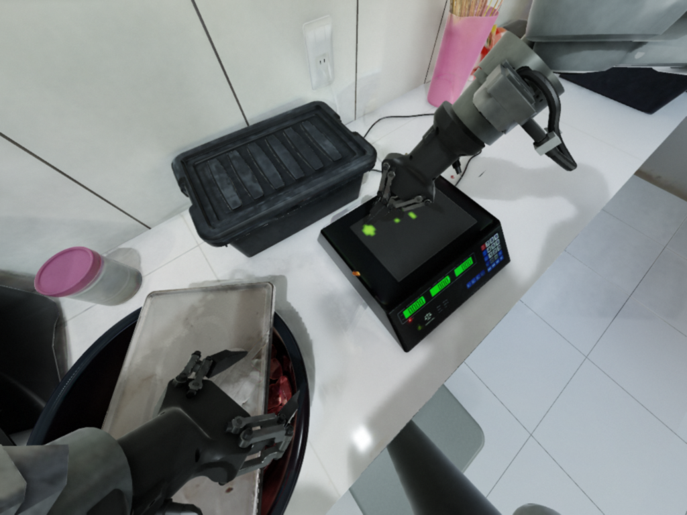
Depth-wise, the jar near (118, 277) or the pink container near (455, 51): which comes first? Return JSON. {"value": "jar"}
What distance separates pixel (186, 298) from the camera? Give it in cm. Roughly is fine. Return JSON. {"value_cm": 36}
Compute the depth of the black box lid near (274, 155) in camera coordinates. Give it in cm. Roughly is fine. Return JSON. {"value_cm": 49}
Please compare the black storage box near (323, 202) and pixel (277, 345) and say which is nearer to the camera. Return JSON. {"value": "pixel (277, 345)"}
